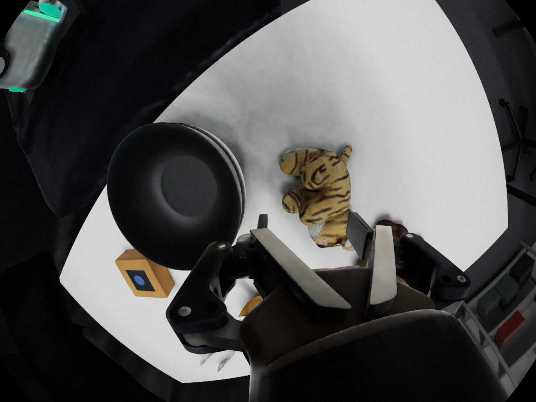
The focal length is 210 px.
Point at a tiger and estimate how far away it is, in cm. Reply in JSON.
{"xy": [331, 203], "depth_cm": 22.3}
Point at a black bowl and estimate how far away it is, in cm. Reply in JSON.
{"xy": [166, 199], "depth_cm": 28.1}
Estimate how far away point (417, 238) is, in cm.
11.1
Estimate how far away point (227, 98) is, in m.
0.253
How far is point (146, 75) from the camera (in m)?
0.202
